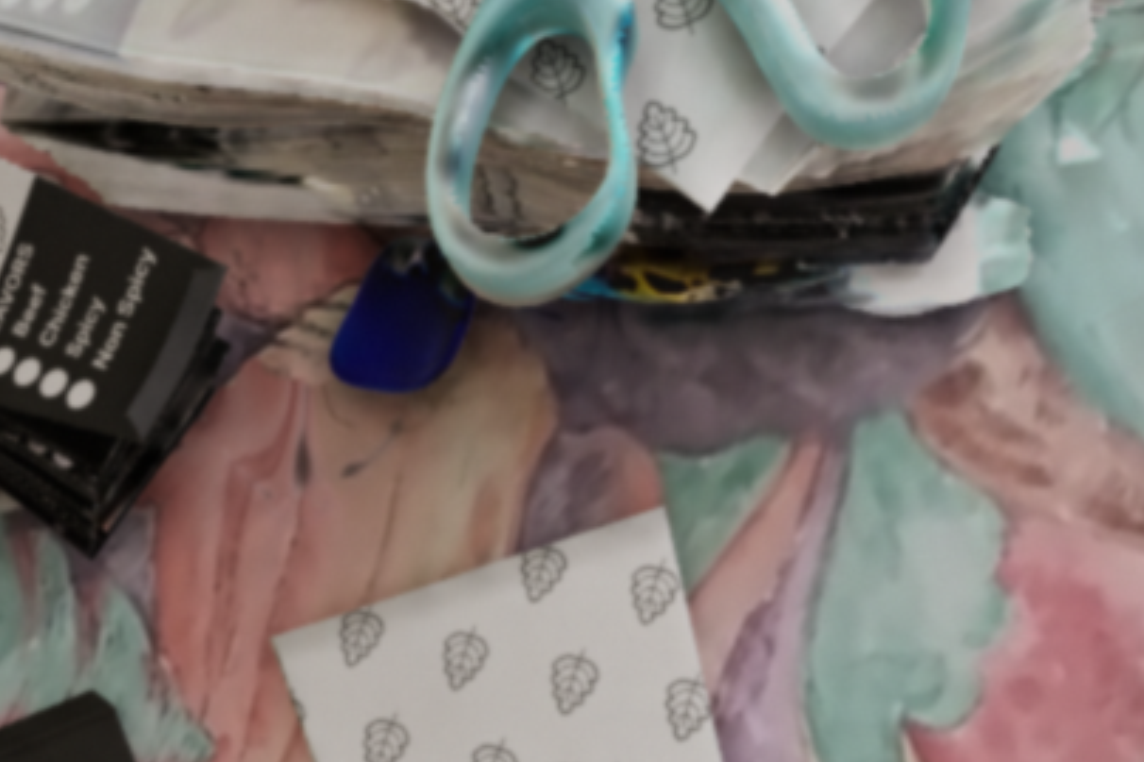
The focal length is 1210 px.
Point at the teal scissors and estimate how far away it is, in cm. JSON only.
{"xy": [522, 21], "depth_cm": 26.1}
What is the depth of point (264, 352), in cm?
38.5
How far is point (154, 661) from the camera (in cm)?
36.1
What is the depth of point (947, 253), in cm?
33.0
